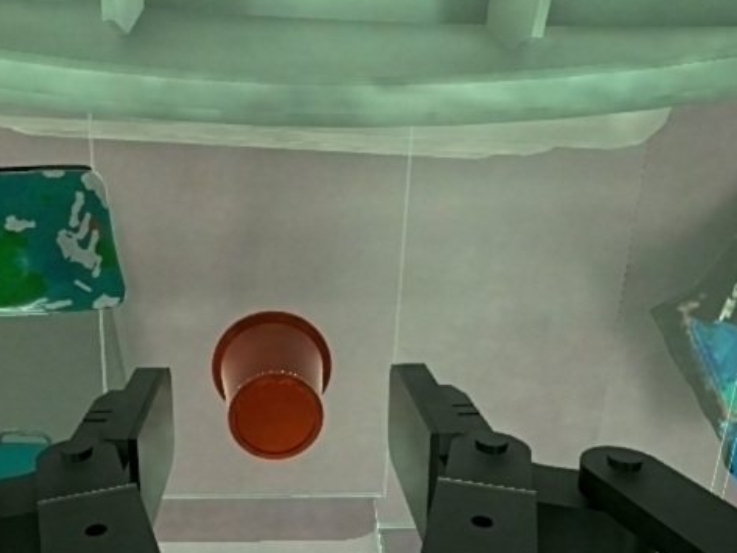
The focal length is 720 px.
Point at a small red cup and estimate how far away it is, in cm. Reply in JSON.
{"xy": [251, 363], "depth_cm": 16.6}
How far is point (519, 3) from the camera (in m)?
0.10
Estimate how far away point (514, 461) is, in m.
0.11
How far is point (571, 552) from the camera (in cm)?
10.6
